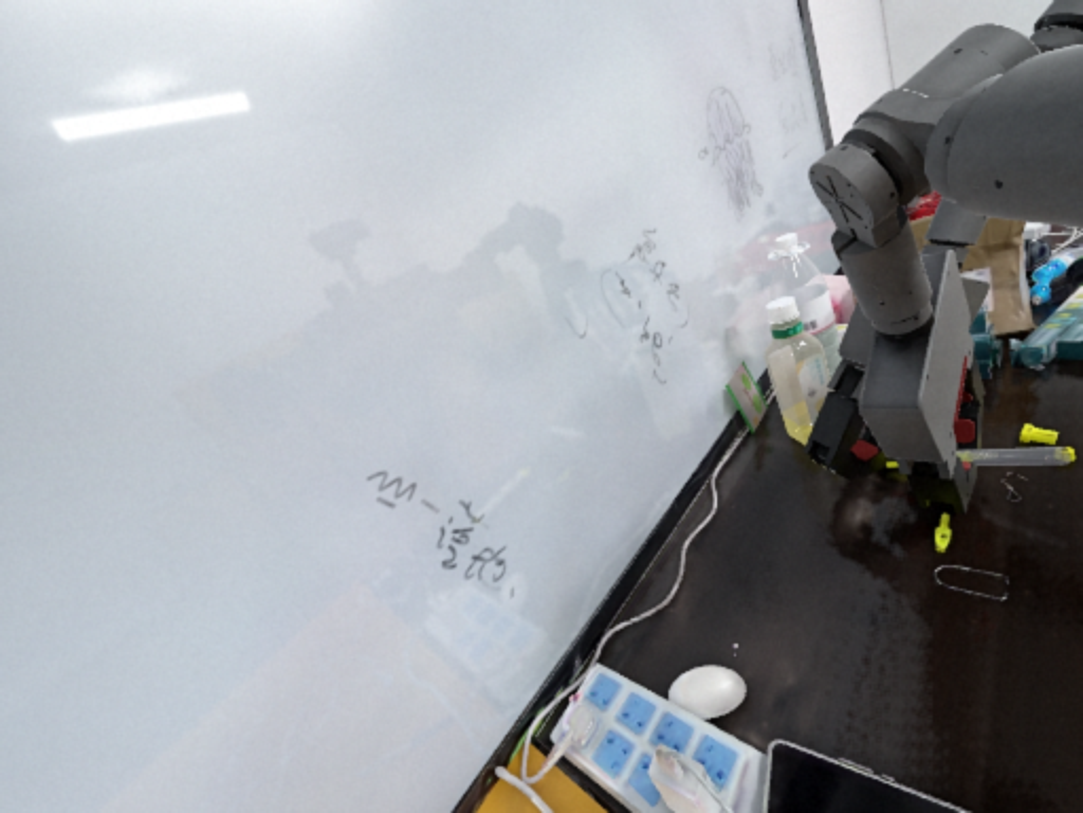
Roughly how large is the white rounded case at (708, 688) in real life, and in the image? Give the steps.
Physical size ~ 5.2 cm
Endpoints: (695, 715), (720, 667)
Apparent size = sqrt((720 - 695)**2 + (715 - 667)**2) = 54 px
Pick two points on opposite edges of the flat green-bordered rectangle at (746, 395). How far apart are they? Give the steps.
Physical size ~ 10.7 cm
Endpoints: (734, 372), (760, 420)
Apparent size = sqrt((760 - 734)**2 + (420 - 372)**2) = 55 px
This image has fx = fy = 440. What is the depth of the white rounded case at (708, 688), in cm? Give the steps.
Depth = focal length * physical size / apparent size = 440 * 5.2 / 54 = 42.4 cm
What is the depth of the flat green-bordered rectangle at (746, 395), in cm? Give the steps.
Depth = focal length * physical size / apparent size = 440 * 10.7 / 55 = 85.6 cm
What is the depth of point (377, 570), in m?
0.408
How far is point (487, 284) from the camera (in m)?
0.489
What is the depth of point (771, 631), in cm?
50.4
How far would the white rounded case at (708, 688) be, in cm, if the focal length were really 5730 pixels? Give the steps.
Depth = focal length * physical size / apparent size = 5730 * 5.2 / 54 = 551.8 cm
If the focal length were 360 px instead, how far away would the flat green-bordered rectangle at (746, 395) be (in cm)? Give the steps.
Depth = focal length * physical size / apparent size = 360 * 10.7 / 55 = 70.0 cm
